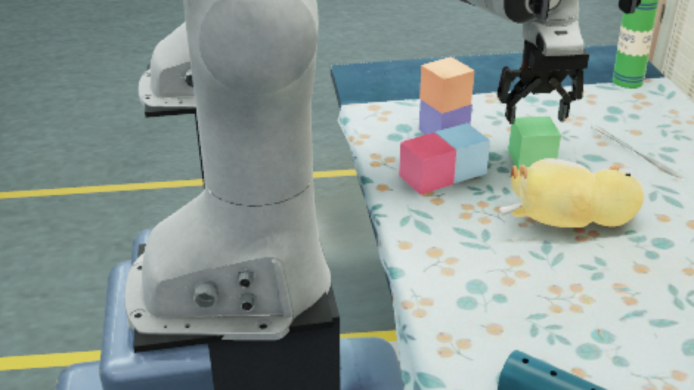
Please tell me the depth of the pinkish-red cube near (x=437, y=172) as seen from the camera.
Options: 2.84 m | 1.41 m
1.41 m
What's the minimum gripper opening that fits around the pinkish-red cube near (x=437, y=172)?
Options: 0.01 m | 0.05 m | 0.09 m | 0.02 m
0.09 m
the orange cube near (x=448, y=73), width
Options: 0.10 m | 0.18 m | 0.05 m | 0.03 m
0.10 m
Camera distance of the yellow plush toy?
Options: 2.34 m | 4.29 m | 0.69 m | 1.27 m
1.27 m
